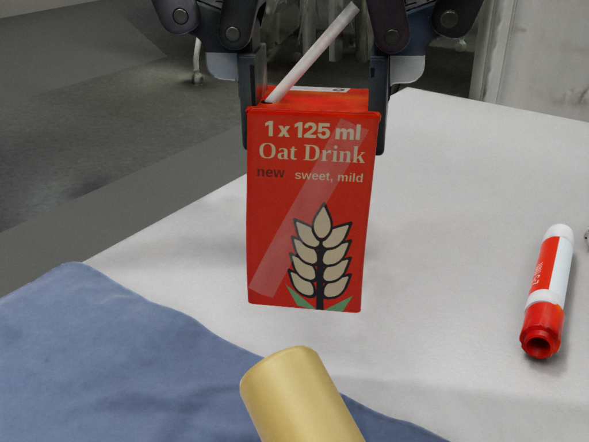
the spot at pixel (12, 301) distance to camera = 14 in.
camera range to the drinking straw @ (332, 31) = 9 in.
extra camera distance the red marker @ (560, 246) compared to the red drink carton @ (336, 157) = 5 in.
